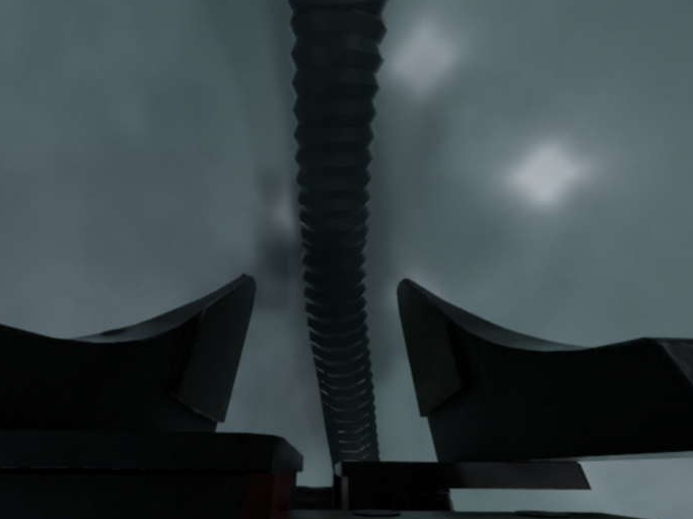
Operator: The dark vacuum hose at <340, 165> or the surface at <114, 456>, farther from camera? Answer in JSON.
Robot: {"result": "dark vacuum hose at <340, 165>"}
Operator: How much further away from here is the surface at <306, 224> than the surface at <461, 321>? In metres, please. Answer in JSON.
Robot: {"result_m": 0.036}
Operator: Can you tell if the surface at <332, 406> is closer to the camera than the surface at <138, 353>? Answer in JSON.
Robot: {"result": false}
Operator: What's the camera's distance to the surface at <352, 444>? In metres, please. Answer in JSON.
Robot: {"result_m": 0.177}
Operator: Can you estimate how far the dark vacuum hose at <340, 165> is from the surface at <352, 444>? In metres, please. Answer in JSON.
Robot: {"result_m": 0.171}
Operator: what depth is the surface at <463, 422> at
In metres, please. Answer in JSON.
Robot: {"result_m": 0.088}
